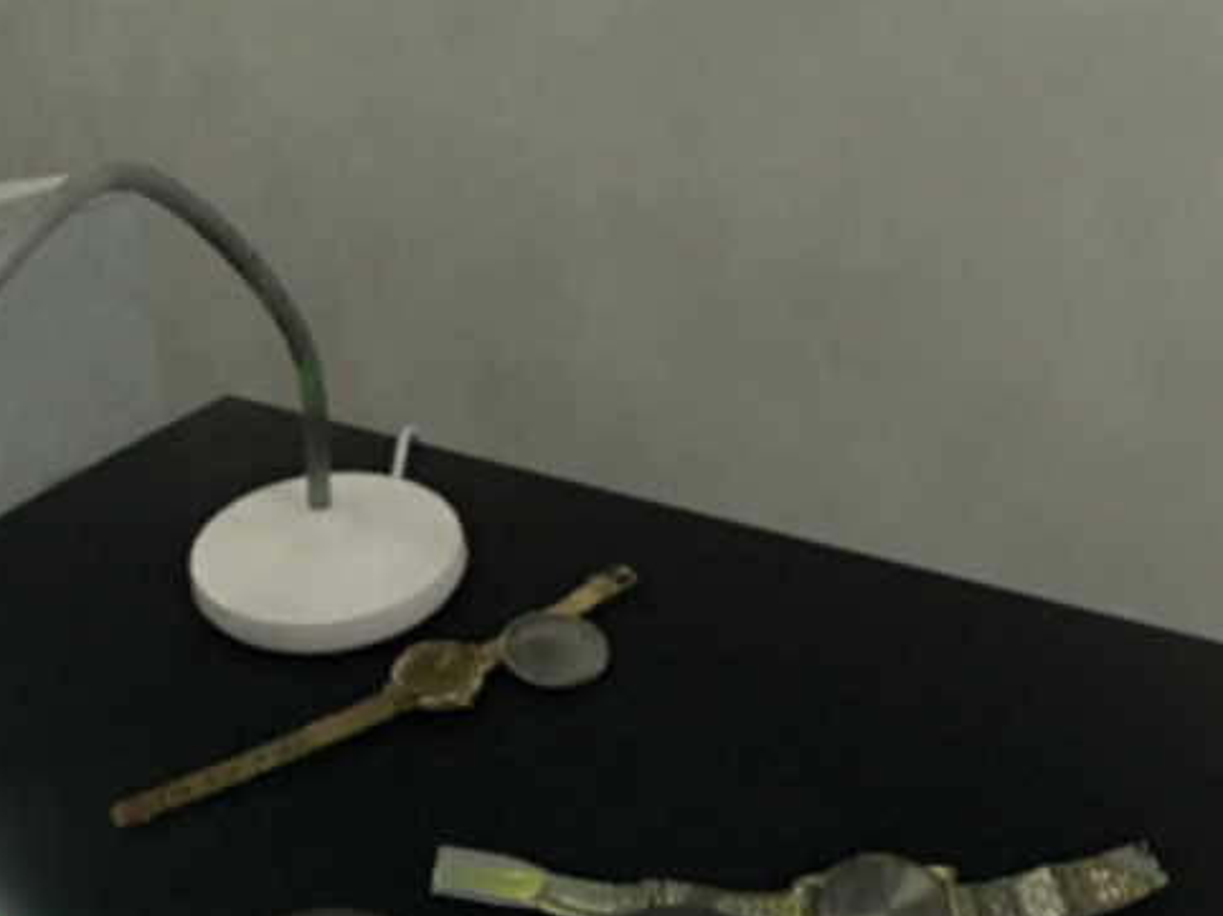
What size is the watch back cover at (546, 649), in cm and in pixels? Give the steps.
Actual span ≈ 3.9 cm
Opposite edges: (499, 649), (605, 649)
Span in the image = 605 - 499 = 106 px
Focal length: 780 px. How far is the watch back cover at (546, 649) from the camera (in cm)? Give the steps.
Depth = focal length · actual span / span in the image = 780 · 3.9 / 106 = 28.7 cm
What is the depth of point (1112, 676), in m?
0.24
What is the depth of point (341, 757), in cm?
23.2
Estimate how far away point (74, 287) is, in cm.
42.6
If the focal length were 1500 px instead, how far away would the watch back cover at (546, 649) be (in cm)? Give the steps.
Depth = focal length · actual span / span in the image = 1500 · 3.9 / 106 = 55.2 cm
